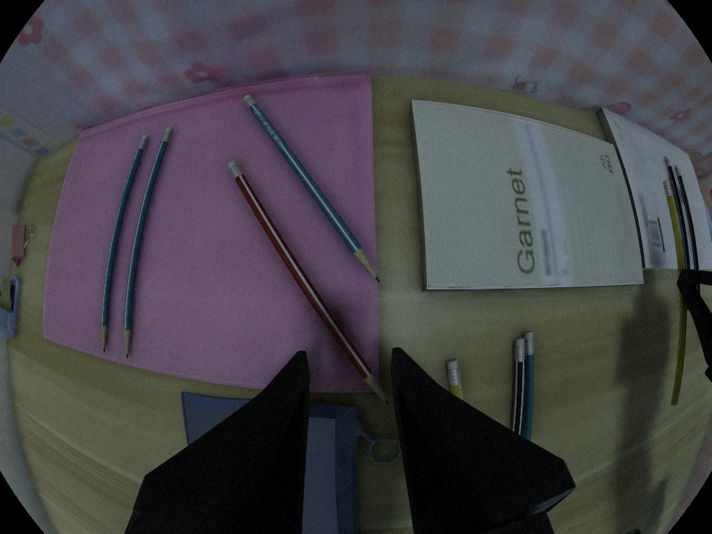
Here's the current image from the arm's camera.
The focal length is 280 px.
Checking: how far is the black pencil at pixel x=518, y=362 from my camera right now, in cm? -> Somewhere near 15.3 centimetres.
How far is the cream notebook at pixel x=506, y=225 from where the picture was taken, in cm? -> 16.0 centimetres.
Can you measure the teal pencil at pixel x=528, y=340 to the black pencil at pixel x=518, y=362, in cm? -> Around 1.6 centimetres, point to point.
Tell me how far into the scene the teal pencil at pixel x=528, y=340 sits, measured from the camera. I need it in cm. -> Approximately 15.5 centimetres.
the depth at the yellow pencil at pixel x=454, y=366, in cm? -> Its depth is about 15.3 centimetres.
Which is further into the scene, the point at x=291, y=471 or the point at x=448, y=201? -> It's the point at x=448, y=201.
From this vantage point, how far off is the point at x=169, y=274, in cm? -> The point at x=169, y=274 sits about 16.7 centimetres away.
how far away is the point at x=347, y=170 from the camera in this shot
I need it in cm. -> That's 17.8 centimetres.
